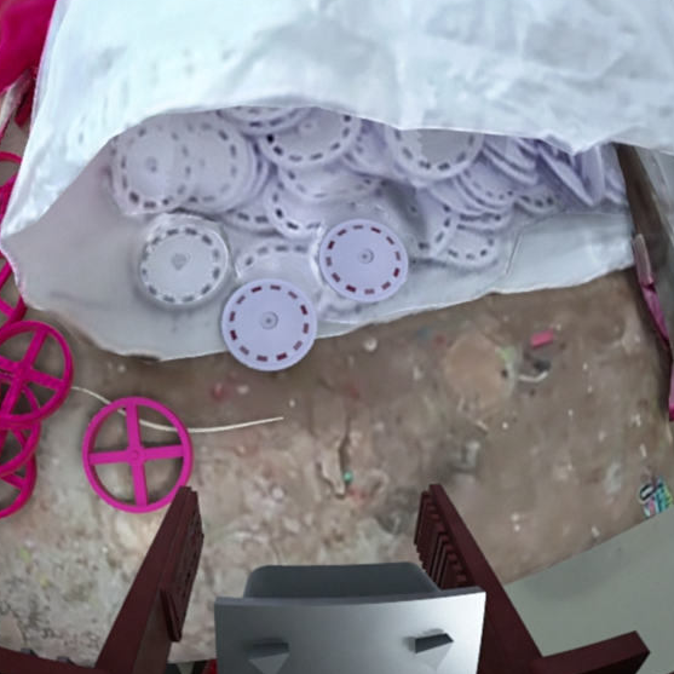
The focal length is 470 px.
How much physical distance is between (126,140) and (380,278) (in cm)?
17.5

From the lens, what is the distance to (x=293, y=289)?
0.861ft

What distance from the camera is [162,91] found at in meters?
0.105

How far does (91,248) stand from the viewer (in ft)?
0.768

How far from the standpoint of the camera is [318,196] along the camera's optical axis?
26.4cm

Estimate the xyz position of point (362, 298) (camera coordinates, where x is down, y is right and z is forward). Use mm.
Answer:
(-22, 14, 265)

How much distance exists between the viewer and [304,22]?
0.118 m

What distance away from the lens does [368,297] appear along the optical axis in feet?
0.872

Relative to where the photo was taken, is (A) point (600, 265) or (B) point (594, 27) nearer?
(B) point (594, 27)

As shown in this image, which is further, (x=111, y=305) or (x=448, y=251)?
(x=448, y=251)

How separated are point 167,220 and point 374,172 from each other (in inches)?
5.07

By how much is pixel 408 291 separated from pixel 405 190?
6.0 cm

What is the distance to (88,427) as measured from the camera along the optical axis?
0.232 metres

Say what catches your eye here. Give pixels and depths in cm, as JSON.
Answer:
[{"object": "white disc", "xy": [275, 326], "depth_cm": 25.2}]

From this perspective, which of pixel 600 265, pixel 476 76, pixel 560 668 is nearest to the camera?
pixel 560 668

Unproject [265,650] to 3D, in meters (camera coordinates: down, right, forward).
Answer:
(0.030, -0.006, 0.038)

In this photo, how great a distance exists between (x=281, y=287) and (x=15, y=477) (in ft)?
0.634

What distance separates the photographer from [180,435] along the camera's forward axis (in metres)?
0.237
